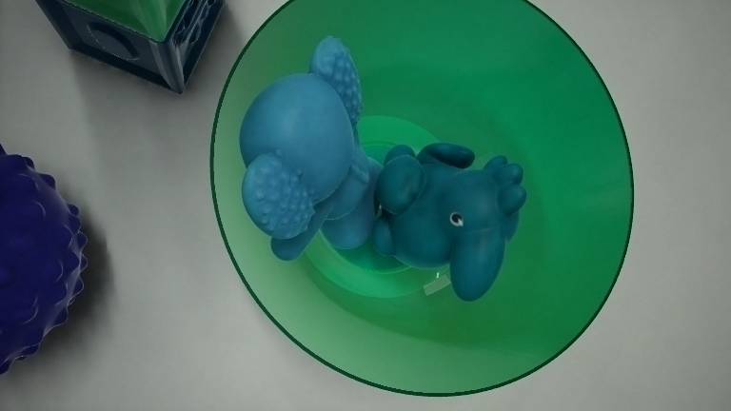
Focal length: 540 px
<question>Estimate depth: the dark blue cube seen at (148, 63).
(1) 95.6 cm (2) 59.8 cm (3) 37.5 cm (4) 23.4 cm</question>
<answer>(4) 23.4 cm</answer>
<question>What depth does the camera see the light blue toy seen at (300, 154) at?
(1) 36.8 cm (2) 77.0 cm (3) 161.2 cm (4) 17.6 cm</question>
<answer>(4) 17.6 cm</answer>
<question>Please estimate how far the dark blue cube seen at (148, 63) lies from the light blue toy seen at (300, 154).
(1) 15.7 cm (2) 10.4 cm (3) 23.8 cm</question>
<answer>(2) 10.4 cm</answer>
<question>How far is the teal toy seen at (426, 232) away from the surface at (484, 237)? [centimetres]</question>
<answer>2.5 cm</answer>
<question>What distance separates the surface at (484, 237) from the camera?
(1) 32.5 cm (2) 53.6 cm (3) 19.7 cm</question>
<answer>(3) 19.7 cm</answer>
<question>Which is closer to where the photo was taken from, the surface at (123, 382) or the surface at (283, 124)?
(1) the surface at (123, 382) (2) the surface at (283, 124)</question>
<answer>(2) the surface at (283, 124)</answer>
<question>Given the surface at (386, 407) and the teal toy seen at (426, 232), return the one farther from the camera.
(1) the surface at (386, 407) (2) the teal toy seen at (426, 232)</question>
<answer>(1) the surface at (386, 407)</answer>
